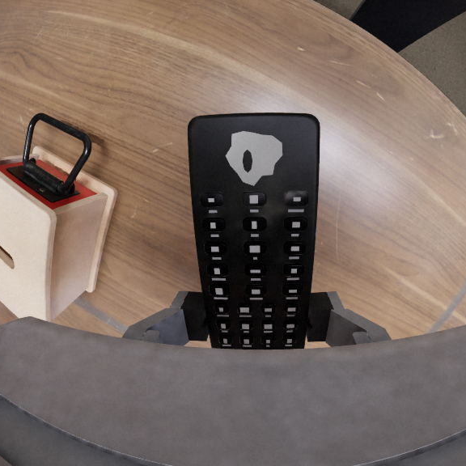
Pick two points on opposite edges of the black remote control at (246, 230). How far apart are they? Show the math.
Real span ≈ 4.5 cm
Opposite edges: (194, 230), (316, 230)
Span in pixels = 316 - 194 = 122 px
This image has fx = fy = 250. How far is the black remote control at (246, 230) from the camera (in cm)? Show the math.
Depth = focal length × real span / span in pixels = 250 × 4.5 / 122 = 9.2 cm
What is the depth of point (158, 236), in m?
0.261
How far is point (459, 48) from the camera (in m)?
0.841
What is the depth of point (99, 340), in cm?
6.3
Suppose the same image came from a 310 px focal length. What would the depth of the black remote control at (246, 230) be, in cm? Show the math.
Depth = focal length × real span / span in pixels = 310 × 4.5 / 122 = 11.4 cm
